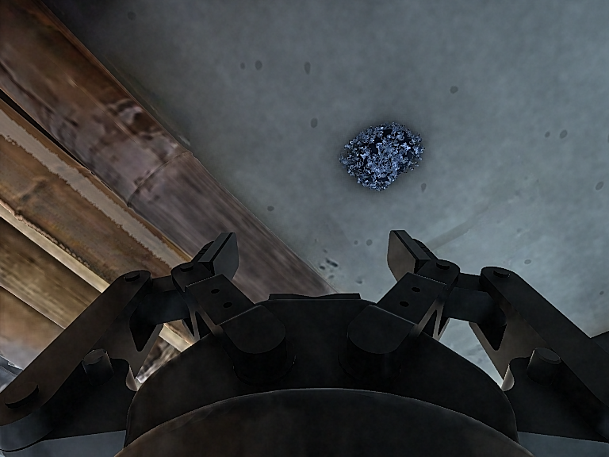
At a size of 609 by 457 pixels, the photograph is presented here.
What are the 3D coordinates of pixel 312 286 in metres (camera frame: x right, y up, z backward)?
(0.008, -0.062, -0.283)

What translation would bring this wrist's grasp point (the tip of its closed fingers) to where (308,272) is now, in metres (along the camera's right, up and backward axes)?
(-0.001, -0.040, -0.133)

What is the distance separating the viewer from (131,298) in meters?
0.088

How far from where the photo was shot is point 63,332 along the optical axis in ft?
0.243

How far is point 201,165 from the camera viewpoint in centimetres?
26.7

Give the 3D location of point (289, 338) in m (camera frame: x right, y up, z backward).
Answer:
(-0.004, -0.030, -0.072)

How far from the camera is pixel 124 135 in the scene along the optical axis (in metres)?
0.225

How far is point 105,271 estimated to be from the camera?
0.261 m

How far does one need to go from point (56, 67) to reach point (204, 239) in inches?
6.88

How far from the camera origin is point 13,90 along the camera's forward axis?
0.691 ft

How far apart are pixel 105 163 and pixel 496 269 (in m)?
0.280

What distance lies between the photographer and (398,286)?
0.271 feet

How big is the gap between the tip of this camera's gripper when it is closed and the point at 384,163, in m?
0.149

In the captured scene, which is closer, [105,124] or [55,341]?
[55,341]

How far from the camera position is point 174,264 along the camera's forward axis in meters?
0.282

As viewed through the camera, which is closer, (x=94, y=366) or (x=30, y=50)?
(x=94, y=366)

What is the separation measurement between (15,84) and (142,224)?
0.463 ft

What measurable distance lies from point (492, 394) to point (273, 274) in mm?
221

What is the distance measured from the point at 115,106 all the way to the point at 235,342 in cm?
25.5

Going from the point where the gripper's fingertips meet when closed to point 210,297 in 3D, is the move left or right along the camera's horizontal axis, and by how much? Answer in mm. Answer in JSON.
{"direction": "left", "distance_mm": 33}

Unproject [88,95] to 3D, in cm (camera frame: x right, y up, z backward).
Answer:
(-17.5, 10.8, -21.6)

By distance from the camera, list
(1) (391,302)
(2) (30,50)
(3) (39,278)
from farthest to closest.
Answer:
1. (3) (39,278)
2. (2) (30,50)
3. (1) (391,302)

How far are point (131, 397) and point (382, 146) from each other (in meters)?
0.253

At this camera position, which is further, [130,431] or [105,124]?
[105,124]

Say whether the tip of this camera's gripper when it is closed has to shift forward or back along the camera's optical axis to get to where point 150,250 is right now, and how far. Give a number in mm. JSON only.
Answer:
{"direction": "forward", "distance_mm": 116}

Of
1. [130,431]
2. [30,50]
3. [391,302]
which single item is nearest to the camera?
[130,431]

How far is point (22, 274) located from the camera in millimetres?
287
